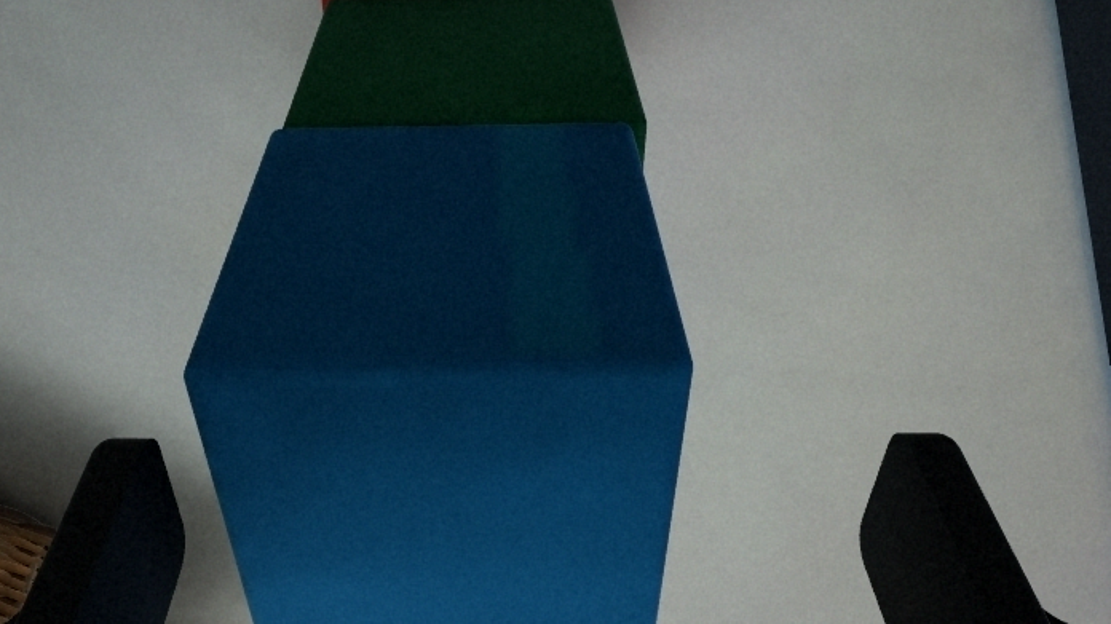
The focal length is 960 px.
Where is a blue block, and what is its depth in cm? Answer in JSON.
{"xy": [436, 385], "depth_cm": 9.1}
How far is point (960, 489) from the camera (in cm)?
10.3
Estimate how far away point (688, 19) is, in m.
0.225
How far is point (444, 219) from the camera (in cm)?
11.0
